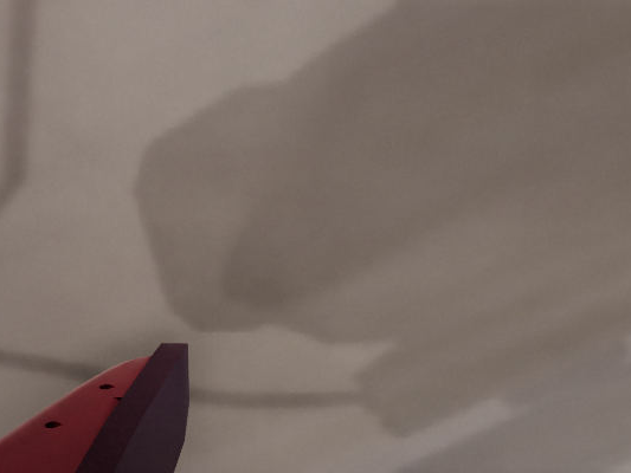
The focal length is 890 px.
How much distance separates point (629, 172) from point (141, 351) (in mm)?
75

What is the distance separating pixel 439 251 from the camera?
0.422 ft

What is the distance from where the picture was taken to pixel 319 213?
0.120 metres

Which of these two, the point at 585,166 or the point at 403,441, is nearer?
the point at 585,166

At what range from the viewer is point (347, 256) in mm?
126

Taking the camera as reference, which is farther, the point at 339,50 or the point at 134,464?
the point at 339,50

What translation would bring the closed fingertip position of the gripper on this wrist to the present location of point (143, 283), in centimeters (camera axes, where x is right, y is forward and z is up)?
(-1.9, 0.5, 1.1)

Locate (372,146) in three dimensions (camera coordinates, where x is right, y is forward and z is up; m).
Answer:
(0.007, 0.115, 0.012)

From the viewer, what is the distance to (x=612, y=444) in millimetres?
166

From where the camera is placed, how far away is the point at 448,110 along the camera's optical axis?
0.375 ft

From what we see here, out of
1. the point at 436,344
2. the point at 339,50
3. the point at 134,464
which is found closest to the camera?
the point at 134,464

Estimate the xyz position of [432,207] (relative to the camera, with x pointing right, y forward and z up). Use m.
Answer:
(0.016, 0.124, 0.004)

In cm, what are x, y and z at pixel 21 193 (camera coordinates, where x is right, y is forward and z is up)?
(-3.7, 11.0, 0.5)

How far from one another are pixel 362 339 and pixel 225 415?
2.6cm

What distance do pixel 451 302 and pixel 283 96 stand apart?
0.149 feet

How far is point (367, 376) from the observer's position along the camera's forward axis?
0.142m

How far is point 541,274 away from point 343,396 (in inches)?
1.46

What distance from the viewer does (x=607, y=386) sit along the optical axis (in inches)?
6.10

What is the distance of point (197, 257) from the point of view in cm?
12.1

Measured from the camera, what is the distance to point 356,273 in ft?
0.421

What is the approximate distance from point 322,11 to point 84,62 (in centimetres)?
2.8

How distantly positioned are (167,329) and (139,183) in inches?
1.01

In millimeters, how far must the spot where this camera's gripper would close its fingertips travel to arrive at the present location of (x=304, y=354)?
20

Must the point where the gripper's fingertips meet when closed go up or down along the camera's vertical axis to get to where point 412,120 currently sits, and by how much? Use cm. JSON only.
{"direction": "up", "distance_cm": 3.3}

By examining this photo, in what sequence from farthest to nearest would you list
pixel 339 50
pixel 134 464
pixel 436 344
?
pixel 436 344
pixel 339 50
pixel 134 464

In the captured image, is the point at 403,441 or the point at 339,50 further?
the point at 403,441

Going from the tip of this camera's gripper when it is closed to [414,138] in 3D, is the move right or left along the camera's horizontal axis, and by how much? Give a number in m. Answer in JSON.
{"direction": "right", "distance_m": 0.017}
